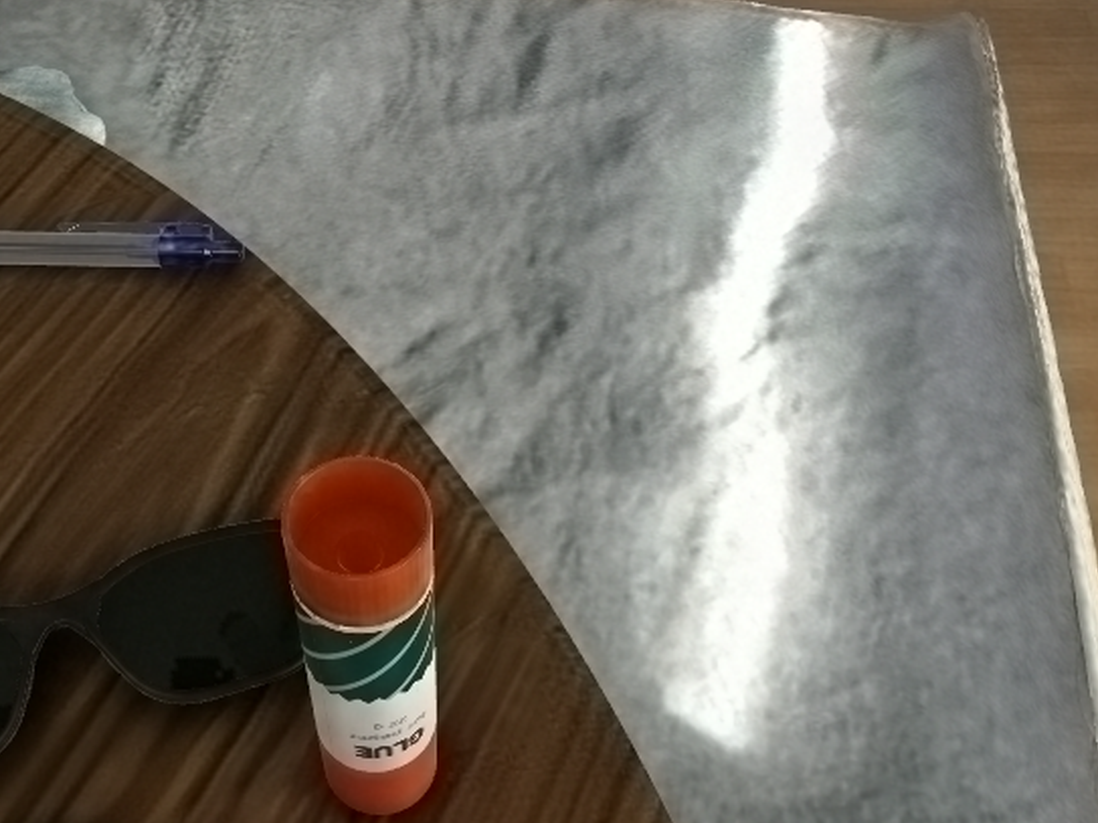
<question>narrower than 1cm, the glue stick at x=387, y=720?</question>
<answer>No.</answer>
<question>Of the pen at x=197, y=251 and the glue stick at x=387, y=720, which sits deeper in the scene?</question>
<answer>The pen.</answer>
